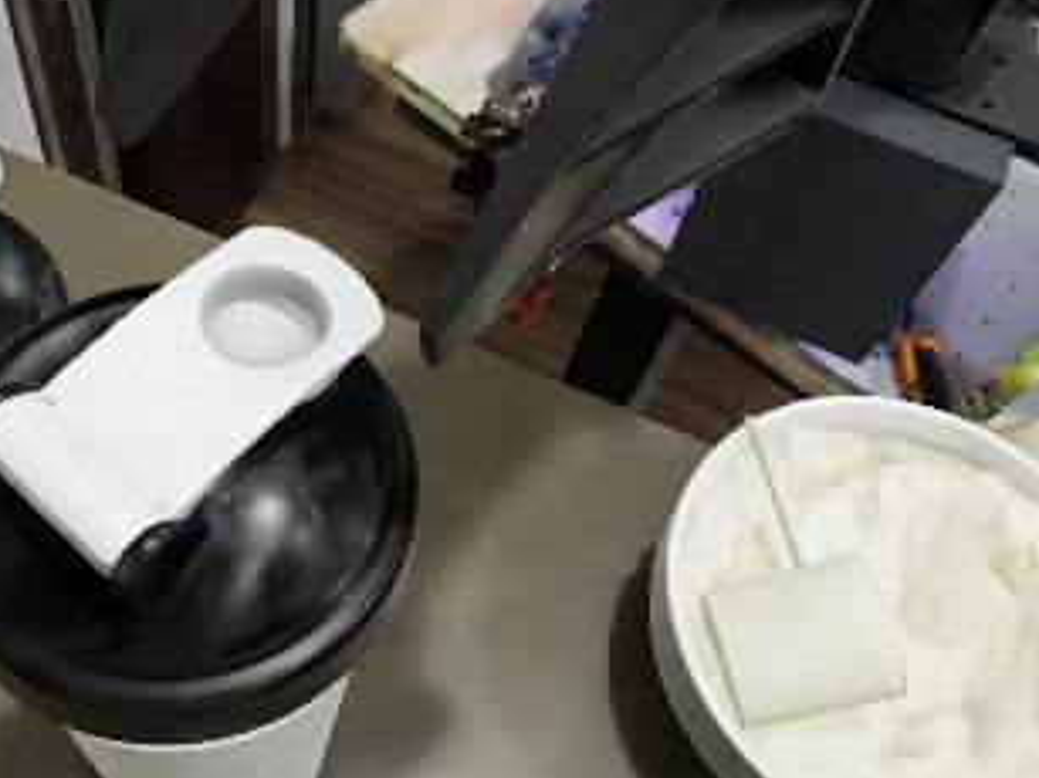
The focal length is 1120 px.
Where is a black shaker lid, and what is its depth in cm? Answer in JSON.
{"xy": [147, 532], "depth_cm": 17.7}
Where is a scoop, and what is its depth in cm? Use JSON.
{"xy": [790, 668], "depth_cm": 33.6}
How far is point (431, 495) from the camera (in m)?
0.444
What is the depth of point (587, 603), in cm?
42.6
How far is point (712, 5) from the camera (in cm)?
13.4
